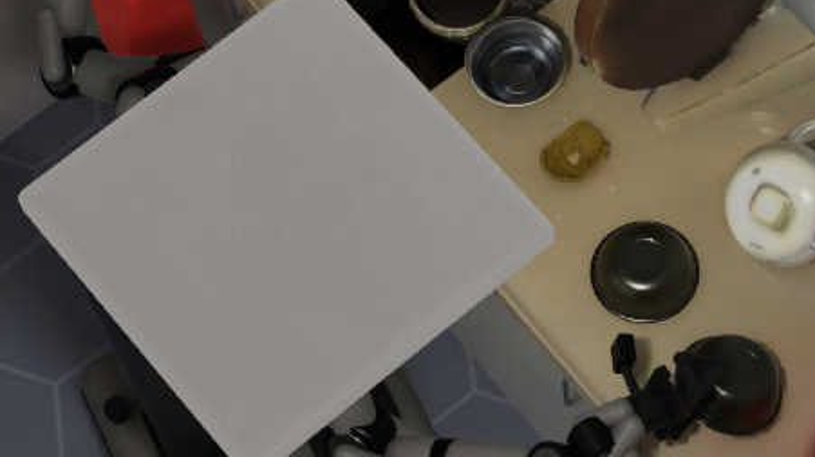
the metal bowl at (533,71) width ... 14 cm
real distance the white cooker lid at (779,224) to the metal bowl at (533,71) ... 45 cm
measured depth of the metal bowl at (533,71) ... 421 cm
